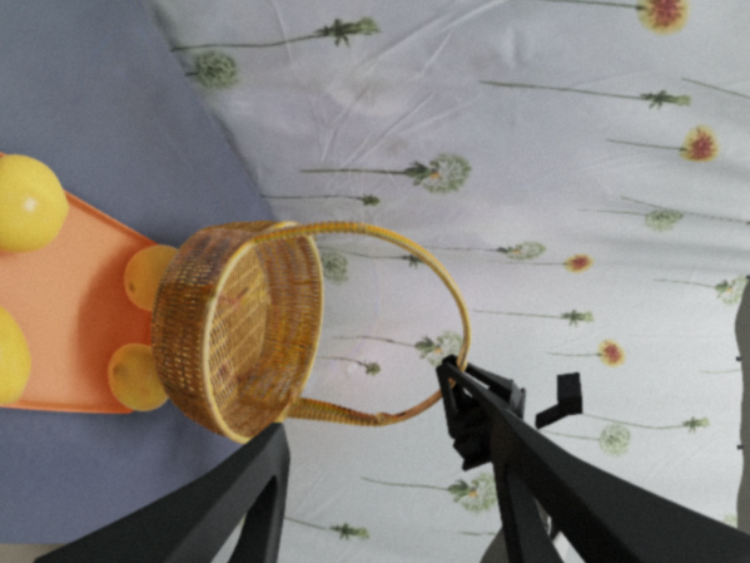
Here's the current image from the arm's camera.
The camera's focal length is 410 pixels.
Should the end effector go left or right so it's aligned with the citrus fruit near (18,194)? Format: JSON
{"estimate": "left"}

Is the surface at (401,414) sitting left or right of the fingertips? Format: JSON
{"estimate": "right"}

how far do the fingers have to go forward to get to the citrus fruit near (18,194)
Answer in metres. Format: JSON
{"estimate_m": 0.134}

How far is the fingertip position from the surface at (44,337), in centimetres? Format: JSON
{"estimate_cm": 39.2}

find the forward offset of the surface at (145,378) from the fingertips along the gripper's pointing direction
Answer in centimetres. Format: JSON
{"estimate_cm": 22.8}

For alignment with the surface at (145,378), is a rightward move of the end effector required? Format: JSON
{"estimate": false}

